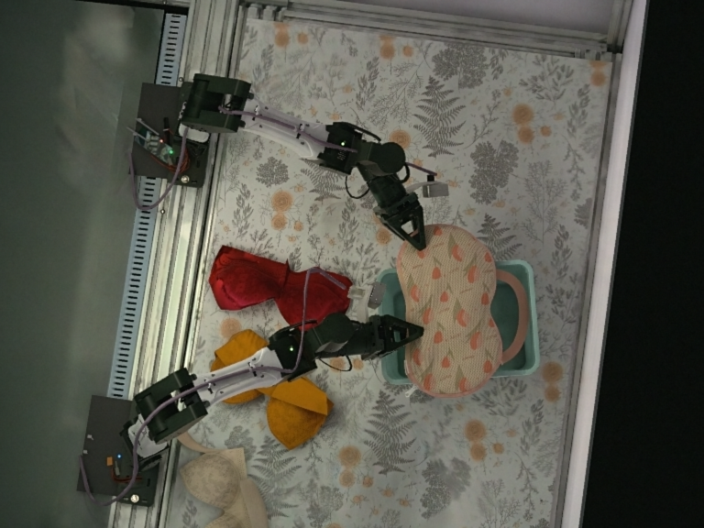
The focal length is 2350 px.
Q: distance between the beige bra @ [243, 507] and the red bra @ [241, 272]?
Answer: 0.44 metres
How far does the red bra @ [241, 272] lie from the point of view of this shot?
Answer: 4.40 metres
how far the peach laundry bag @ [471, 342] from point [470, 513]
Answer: 0.36 metres
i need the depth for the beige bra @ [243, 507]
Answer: 4.38 metres
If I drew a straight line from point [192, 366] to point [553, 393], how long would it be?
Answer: 0.68 metres
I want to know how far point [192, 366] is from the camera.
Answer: 4.45 metres
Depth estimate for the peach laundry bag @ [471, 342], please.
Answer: 4.19 metres
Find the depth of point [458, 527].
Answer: 4.35 metres
